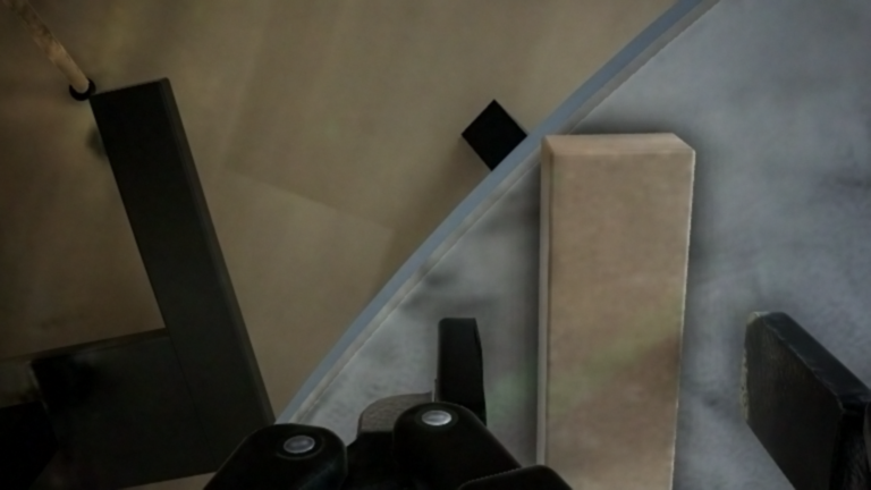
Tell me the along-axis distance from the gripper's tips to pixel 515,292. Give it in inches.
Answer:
0.3 inches
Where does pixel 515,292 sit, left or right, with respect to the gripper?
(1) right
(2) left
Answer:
2
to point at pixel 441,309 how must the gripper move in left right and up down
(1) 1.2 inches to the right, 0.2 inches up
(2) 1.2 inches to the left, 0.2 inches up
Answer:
2
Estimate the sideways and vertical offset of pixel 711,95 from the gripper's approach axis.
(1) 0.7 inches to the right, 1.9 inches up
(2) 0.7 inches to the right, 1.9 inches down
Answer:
1
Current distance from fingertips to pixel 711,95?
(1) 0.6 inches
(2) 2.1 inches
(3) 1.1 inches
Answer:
2
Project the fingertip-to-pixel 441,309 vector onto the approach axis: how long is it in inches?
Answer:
0.3 inches
